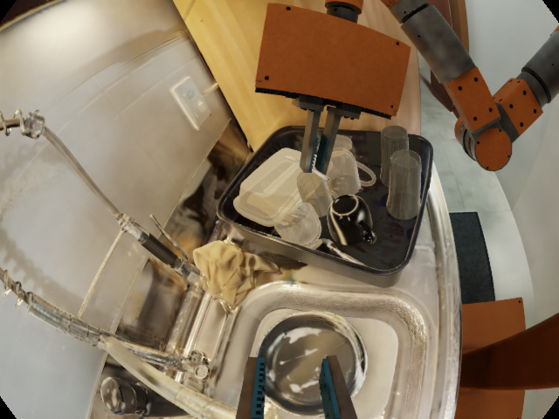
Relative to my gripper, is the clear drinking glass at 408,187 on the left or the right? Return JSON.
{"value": "right"}
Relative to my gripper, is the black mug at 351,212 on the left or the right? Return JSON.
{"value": "right"}
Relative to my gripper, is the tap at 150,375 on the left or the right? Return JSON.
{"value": "left"}
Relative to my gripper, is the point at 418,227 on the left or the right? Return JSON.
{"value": "right"}
